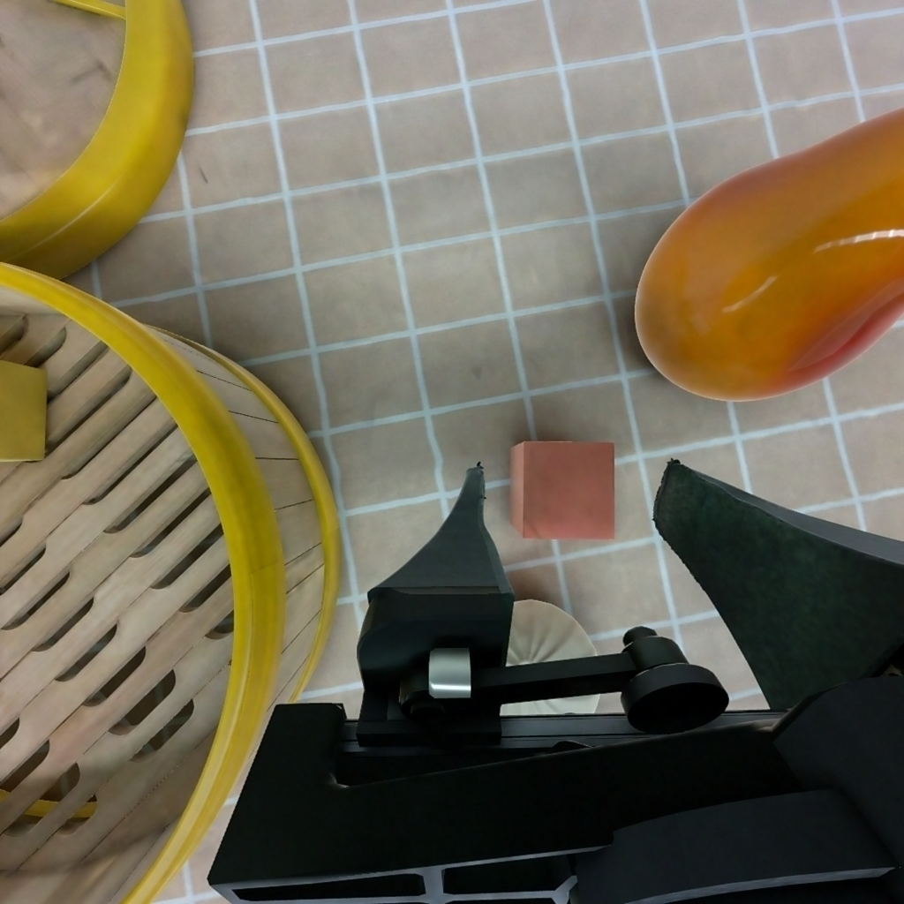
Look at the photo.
**Estimate the distance between the camera and the steamer basket at (258, 546).
1) 97 mm 2) 171 mm 3) 301 mm**
1) 97 mm

**Tell me if the coral cube at (547, 474) would slide into a 90 mm opening without touching the sides.
1) No 2) Yes**
2) Yes

